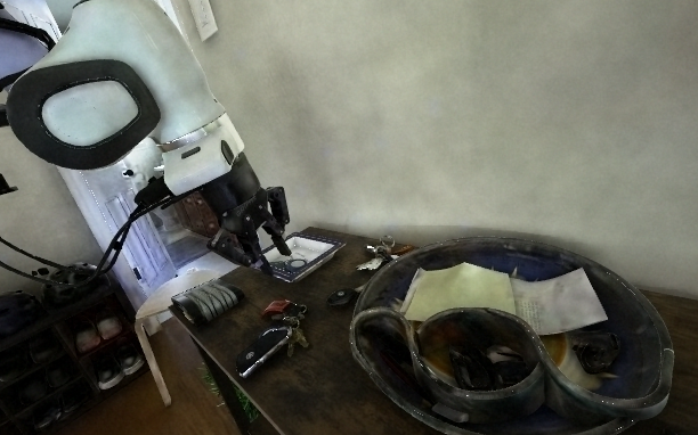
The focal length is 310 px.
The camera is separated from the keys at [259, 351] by 37.4 centimeters.
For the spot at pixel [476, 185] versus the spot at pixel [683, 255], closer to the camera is the spot at pixel [683, 255].
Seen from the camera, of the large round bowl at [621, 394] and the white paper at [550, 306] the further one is the white paper.
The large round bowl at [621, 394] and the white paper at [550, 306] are 10.1 centimeters apart.
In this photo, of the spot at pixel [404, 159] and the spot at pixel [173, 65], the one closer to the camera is the spot at pixel [173, 65].
